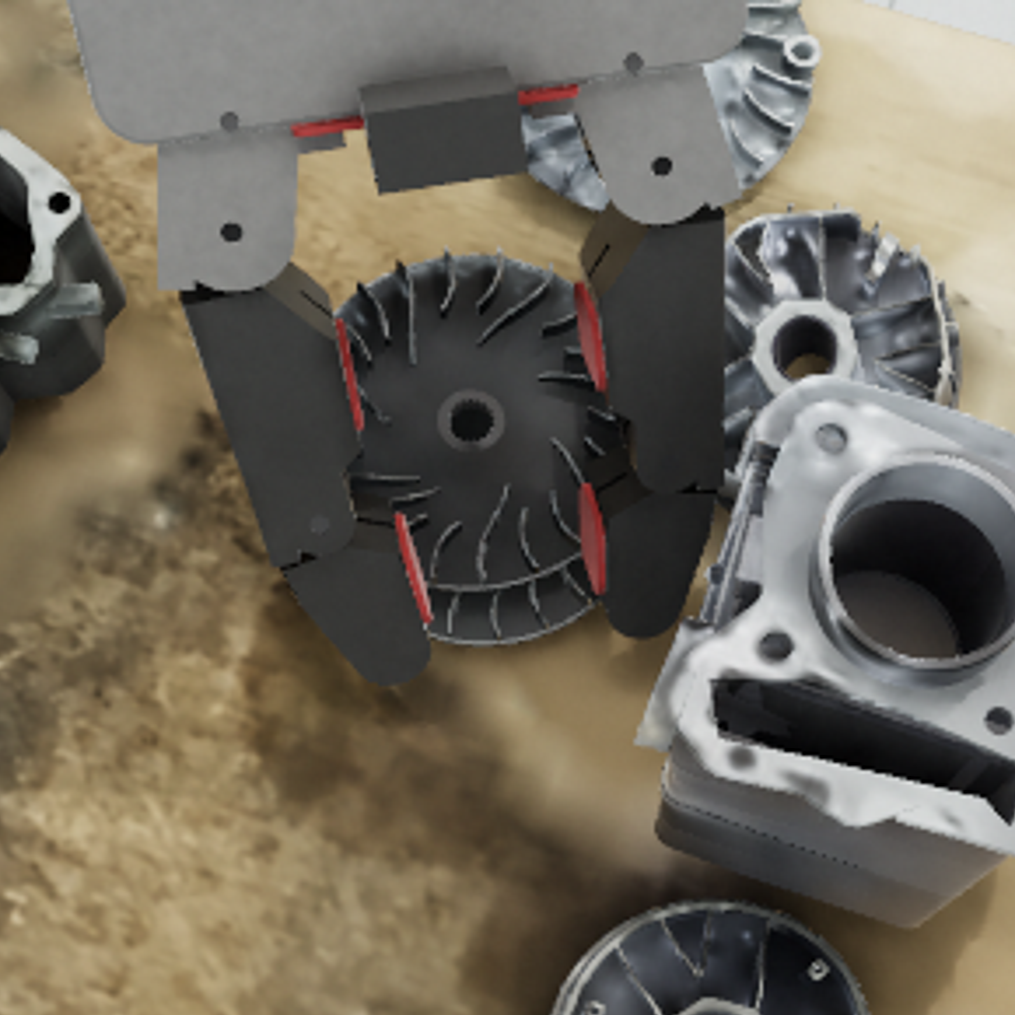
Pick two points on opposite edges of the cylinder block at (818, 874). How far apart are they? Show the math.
Real span ≈ 9.2 cm
Endpoints: (658, 815), (930, 916)
Apparent span = sqrt((930 - 658)^2 + (916 - 815)^2) = 290 px
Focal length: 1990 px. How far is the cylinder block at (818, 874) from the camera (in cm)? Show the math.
Depth = focal length * real span / apparent span = 1990 * 9.2 / 290 = 63.1 cm
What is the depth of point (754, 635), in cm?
51.6
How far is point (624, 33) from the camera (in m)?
0.539
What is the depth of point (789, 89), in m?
0.742
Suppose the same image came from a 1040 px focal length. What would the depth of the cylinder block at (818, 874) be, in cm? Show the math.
Depth = focal length * real span / apparent span = 1040 * 9.2 / 290 = 33.0 cm
